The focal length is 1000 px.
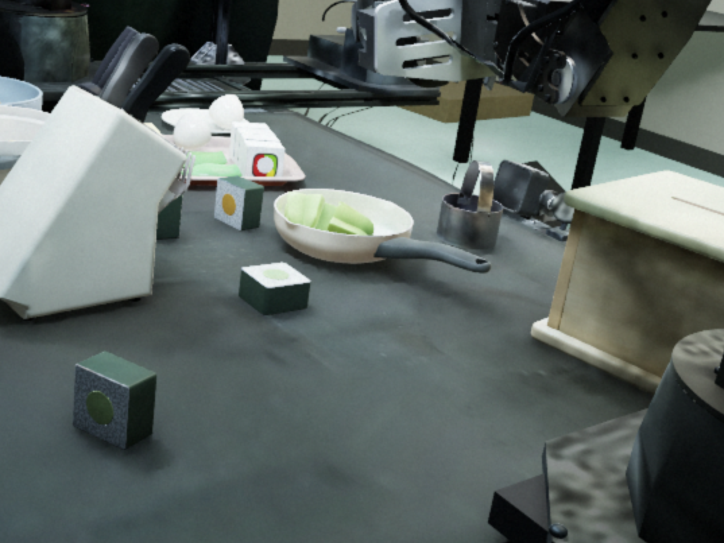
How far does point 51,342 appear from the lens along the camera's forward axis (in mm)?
607

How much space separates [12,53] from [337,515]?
2.479 ft

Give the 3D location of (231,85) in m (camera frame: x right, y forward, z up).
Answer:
(-0.181, 1.374, 0.257)

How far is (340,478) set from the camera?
51.3 centimetres

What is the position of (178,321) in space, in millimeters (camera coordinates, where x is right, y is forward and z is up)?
(-121, 659, -33)

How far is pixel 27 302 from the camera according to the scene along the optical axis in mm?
616

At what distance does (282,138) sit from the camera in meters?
1.15

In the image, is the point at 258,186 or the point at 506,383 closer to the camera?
the point at 506,383

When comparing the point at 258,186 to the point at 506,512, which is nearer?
the point at 506,512

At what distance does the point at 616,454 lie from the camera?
506 millimetres

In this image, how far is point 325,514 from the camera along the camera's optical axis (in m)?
0.48

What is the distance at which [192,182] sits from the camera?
927 millimetres

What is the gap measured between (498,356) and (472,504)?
0.18 meters

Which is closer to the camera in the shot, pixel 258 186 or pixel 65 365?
pixel 65 365

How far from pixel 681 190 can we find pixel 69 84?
67.9cm

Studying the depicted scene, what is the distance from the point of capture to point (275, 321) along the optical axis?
0.68 m

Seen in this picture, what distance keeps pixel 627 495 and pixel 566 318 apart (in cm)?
23.5
